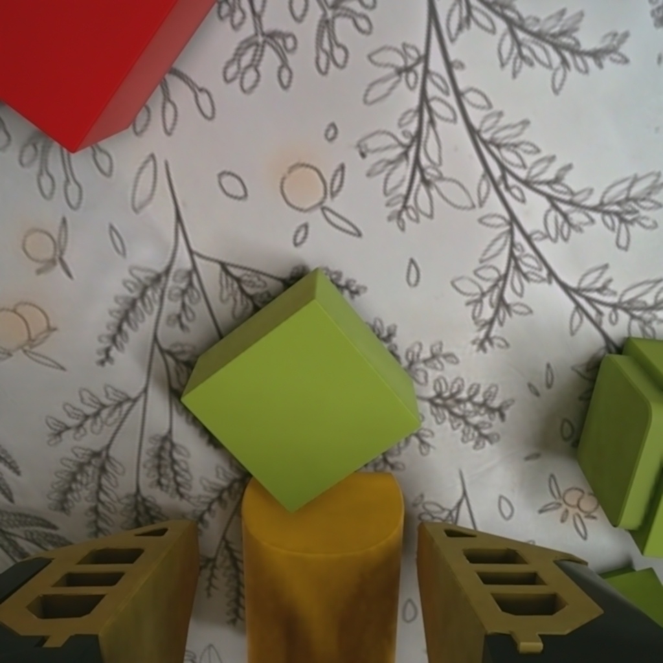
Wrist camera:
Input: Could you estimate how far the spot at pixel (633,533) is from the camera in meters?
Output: That's 0.143 m.
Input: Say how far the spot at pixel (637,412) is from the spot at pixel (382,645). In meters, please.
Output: My estimate is 0.071 m.
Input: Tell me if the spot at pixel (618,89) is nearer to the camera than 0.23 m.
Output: Yes
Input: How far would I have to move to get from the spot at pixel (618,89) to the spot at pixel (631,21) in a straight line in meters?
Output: 0.011 m or so.
